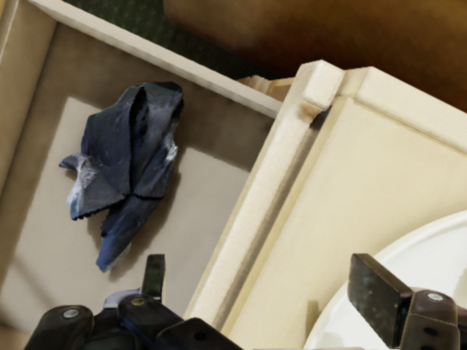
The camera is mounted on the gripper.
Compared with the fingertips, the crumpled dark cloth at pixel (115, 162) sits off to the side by 9 centimeters left.
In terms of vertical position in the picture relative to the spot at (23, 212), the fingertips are further down.
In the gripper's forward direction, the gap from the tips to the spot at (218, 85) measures 14 centimeters.
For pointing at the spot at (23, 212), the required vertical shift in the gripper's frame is down.
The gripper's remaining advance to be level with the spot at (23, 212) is 23 centimeters.
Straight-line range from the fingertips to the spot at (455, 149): 15 centimeters.
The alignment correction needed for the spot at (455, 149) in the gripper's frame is 13 centimeters right and 4 centimeters up.
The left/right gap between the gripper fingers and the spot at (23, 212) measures 19 centimeters left.
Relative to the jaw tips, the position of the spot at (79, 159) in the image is higher.
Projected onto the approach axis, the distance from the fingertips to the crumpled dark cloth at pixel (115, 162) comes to 18 centimeters.
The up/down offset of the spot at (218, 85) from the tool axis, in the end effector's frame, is 8 centimeters up.
